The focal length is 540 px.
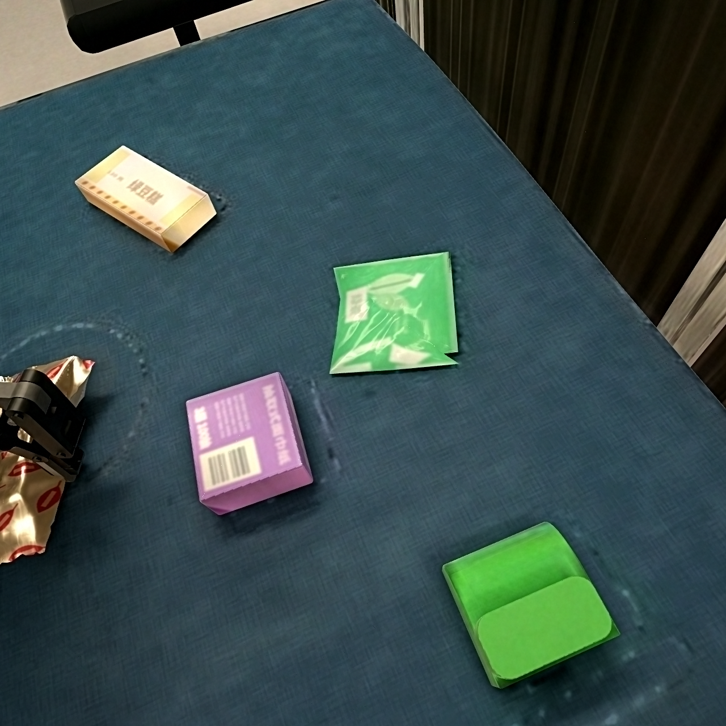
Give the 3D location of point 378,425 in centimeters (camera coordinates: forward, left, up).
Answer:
(36.6, -1.0, -4.2)

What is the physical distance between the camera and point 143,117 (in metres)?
0.556

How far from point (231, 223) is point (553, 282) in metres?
0.271

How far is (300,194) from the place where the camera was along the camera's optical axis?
18.85 inches

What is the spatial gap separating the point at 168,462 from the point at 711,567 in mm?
336

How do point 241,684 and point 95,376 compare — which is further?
point 95,376

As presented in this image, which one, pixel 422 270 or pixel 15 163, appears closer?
pixel 422 270

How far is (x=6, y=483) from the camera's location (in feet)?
1.094

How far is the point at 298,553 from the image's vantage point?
13.01 inches

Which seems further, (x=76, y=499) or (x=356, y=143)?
(x=356, y=143)

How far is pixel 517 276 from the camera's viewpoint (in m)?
0.413

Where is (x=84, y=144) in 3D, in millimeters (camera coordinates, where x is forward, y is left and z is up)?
(544, 278, 218)

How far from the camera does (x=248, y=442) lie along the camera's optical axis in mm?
331

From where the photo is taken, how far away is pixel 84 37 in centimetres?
104.3

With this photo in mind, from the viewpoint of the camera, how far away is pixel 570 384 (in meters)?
0.366

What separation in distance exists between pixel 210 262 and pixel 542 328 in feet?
0.881

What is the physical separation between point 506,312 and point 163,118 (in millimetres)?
404
